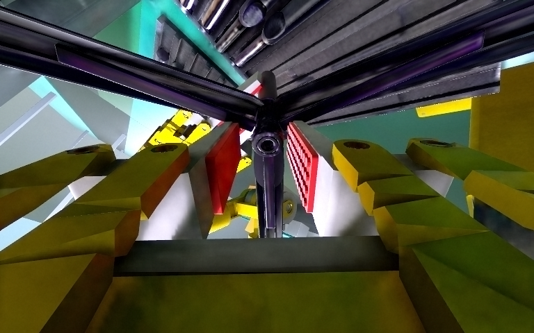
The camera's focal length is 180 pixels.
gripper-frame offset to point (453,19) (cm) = 18.8 to the right, 9.0 up, 11.8 forward
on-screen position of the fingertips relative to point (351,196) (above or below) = above
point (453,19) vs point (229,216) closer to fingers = point (453,19)
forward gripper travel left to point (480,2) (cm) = 10.4
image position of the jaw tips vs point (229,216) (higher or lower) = higher
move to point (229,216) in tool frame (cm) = 8.4 to the left, 25.0 down, 24.0 forward
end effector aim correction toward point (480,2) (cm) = 19.5 to the right, 9.8 up
